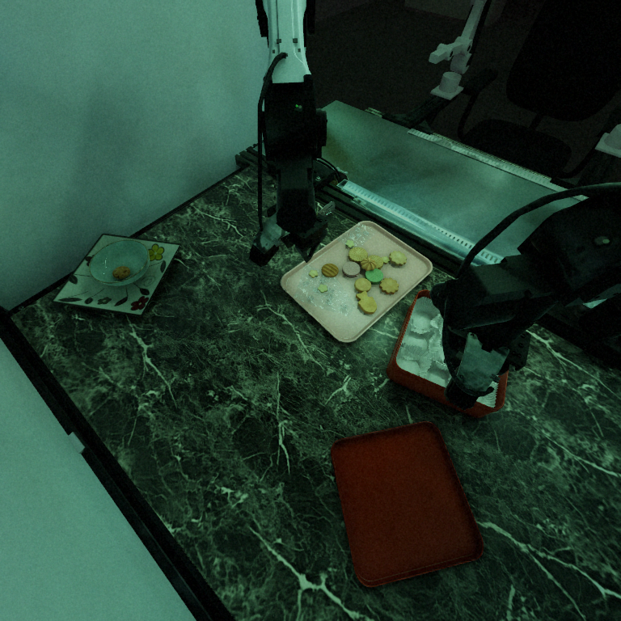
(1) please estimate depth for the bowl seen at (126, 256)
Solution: Approximately 67.6 cm
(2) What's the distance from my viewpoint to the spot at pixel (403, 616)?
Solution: Approximately 37.7 cm
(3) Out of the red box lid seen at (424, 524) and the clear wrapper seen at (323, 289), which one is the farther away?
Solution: The clear wrapper
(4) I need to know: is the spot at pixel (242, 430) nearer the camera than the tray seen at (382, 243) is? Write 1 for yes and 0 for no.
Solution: 1
